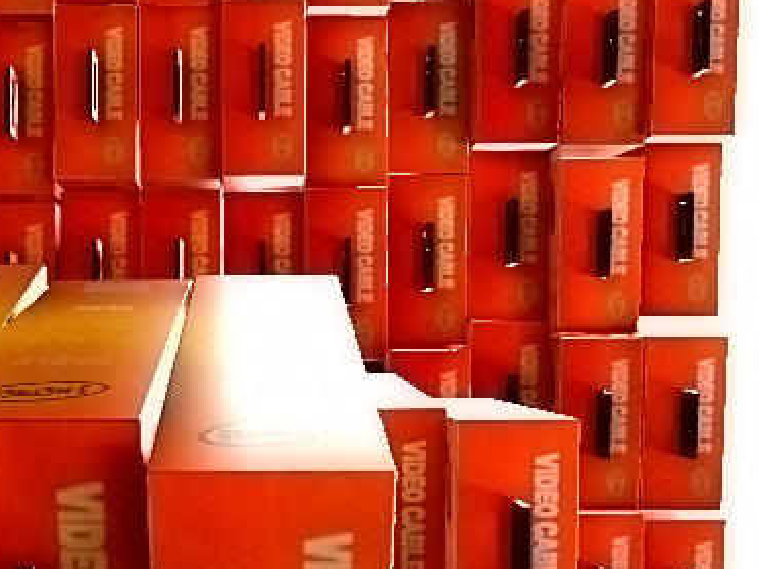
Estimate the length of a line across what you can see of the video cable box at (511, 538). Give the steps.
Real size ≈ 4.9 cm
Opposite edges: (445, 538), (576, 538)
Apparent size = 576 - 445 = 131 px
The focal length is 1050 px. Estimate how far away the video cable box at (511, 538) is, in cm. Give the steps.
Distance from the camera = focal length * real size / apparent size = 1050 * 4.9 / 131 = 39.3 cm
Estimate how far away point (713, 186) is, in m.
0.590
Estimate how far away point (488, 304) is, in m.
0.603
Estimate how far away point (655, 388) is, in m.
0.584
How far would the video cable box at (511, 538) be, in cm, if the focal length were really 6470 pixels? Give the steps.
Distance from the camera = focal length * real size / apparent size = 6470 * 4.9 / 131 = 242.0 cm
